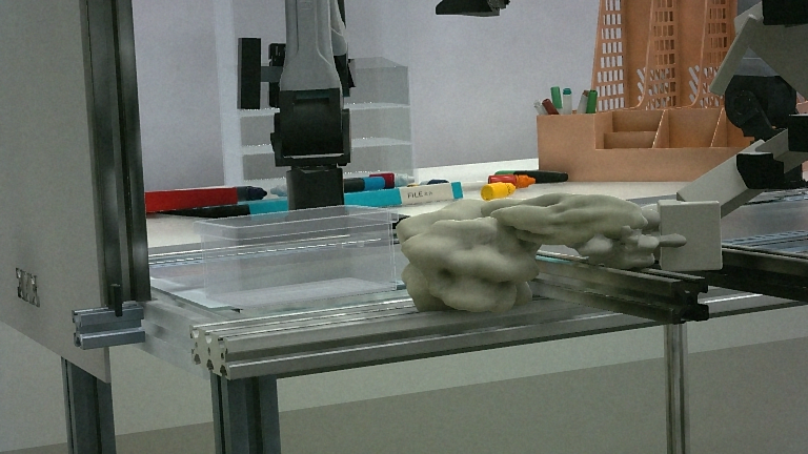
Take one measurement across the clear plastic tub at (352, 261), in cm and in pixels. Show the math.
Physical span ≈ 15.2 cm
Opposite edges: (203, 266), (393, 246)
Span in pixels = √((393 − 203)² + (266 − 246)²) = 191 px
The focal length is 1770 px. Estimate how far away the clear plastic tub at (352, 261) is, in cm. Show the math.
Distance = focal length × physical span / span in pixels = 1770 × 15.2 / 191 = 140.9 cm
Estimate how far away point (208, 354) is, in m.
1.313
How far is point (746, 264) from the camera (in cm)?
134.2
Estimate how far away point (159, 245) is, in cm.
185.6
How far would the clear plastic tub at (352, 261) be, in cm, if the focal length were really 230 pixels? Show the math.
Distance = focal length × physical span / span in pixels = 230 × 15.2 / 191 = 18.3 cm
